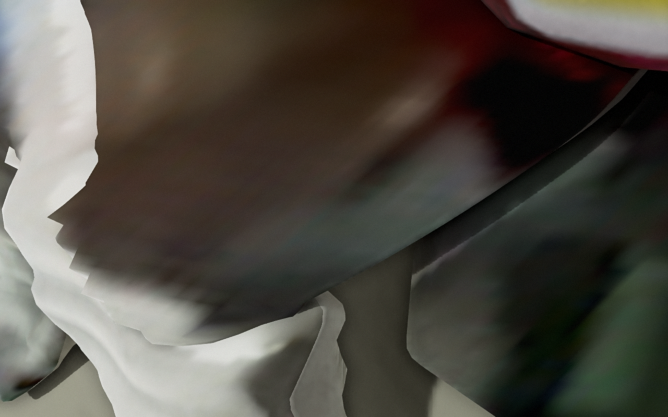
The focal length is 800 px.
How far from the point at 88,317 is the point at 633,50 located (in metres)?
0.09

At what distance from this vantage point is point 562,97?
0.11 m

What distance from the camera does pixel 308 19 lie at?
0.365 ft

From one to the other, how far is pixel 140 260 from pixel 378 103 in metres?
0.04

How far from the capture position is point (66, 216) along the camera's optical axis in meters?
0.11

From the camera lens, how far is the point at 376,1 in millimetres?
111

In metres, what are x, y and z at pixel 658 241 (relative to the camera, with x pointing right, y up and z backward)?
(0.048, -0.005, -0.117)

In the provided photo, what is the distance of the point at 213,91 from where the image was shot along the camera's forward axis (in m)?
0.11

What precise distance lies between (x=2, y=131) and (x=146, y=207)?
0.077 feet

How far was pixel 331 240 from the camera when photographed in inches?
4.29

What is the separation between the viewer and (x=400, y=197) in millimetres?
109

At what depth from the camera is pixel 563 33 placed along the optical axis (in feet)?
0.33

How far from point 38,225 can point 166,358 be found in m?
0.03

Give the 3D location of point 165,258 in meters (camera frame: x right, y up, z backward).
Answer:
(-0.023, -0.007, -0.110)

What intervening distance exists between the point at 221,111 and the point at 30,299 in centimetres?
6.2

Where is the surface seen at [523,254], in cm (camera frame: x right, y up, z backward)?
(2.8, -0.7, -11.8)

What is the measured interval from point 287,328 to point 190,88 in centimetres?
3.6

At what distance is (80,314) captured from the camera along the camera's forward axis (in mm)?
123
